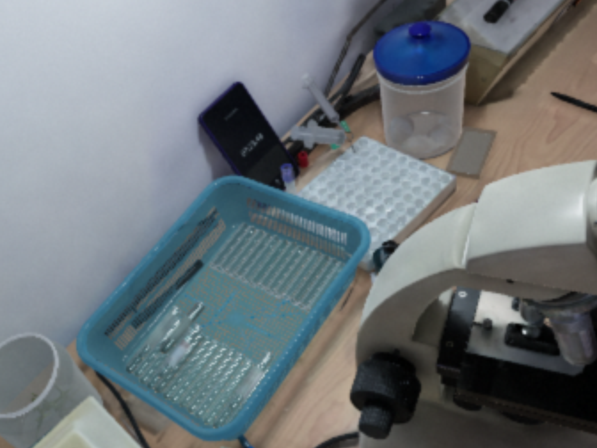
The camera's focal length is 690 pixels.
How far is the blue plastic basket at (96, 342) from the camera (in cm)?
83.8
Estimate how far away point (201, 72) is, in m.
0.839
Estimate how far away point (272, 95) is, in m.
0.958
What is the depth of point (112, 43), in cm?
72.6
